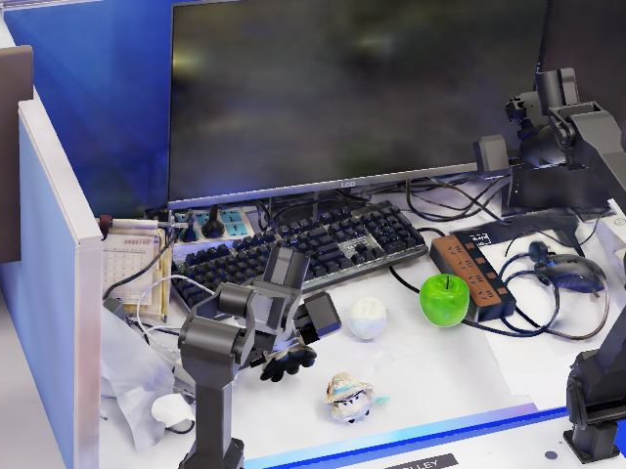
d(the green apple seen at x=435, y=295, the crumpled translucent sheet seen at x=132, y=385) - 0.52m
estimated depth of the straw hat seen at x=360, y=398 - 2.60m
measured depth of the crumpled translucent sheet seen at x=132, y=385 - 2.58m
depth at the spot at pixel x=263, y=417 - 2.61m
distance from camera to the spot at pixel x=173, y=453 - 2.53m
the green apple seen at x=435, y=295 camera distance - 2.78m
